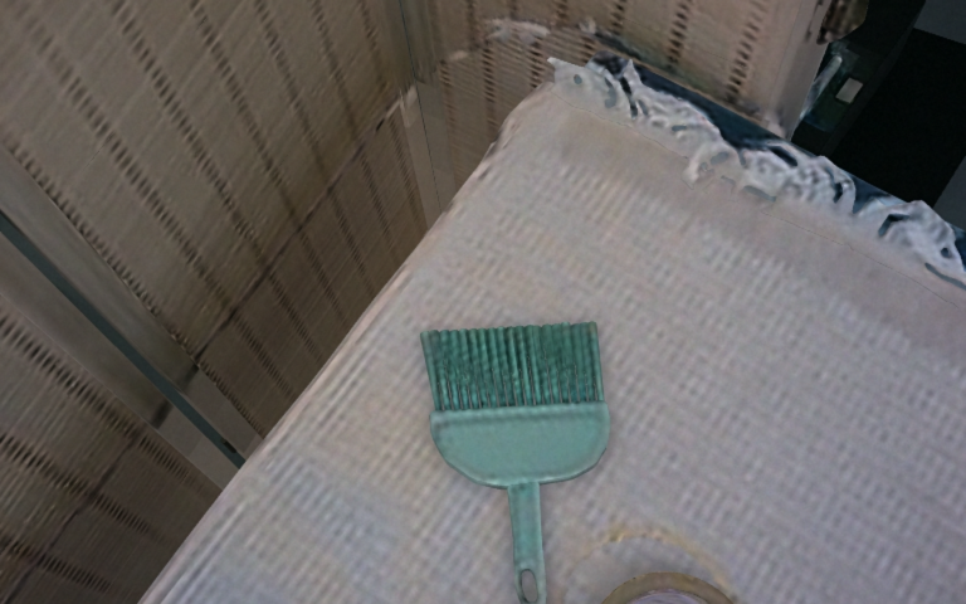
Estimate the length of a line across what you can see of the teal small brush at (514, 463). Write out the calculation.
Actual size ≈ 9.9 cm
Opposite edges: (454, 470), (603, 454)
Size in the image = √((603 − 454)² + (470 − 454)²) = 150 px
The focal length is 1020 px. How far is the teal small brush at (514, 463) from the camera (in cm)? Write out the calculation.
Depth = focal length × actual size / size in the image = 1020 × 9.9 / 150 = 67.3 cm
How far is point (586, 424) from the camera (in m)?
0.681
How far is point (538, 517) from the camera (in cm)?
65.8
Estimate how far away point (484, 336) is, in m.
0.713
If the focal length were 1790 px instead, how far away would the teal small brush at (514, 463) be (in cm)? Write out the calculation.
Depth = focal length × actual size / size in the image = 1790 × 9.9 / 150 = 118.1 cm
